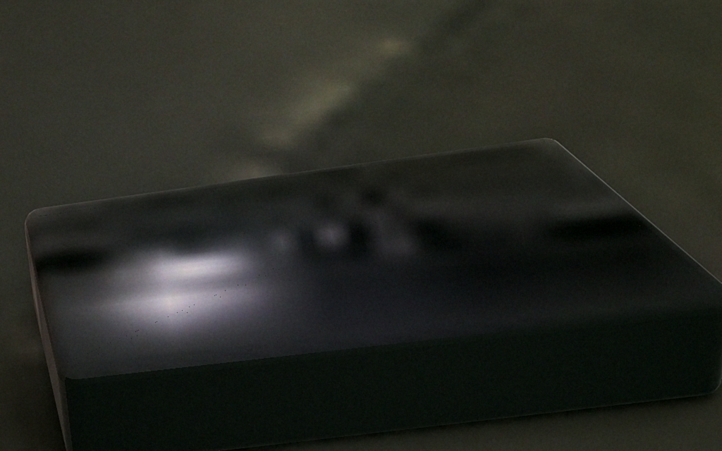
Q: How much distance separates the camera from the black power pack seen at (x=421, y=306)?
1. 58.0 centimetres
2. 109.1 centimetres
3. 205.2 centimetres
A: 1. 58.0 centimetres
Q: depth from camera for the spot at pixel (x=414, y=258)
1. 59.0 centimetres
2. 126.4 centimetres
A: 1. 59.0 centimetres
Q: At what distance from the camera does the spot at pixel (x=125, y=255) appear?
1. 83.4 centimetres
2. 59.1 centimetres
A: 2. 59.1 centimetres
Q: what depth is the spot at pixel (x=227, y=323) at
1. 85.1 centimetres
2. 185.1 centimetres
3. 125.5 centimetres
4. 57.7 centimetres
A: 4. 57.7 centimetres
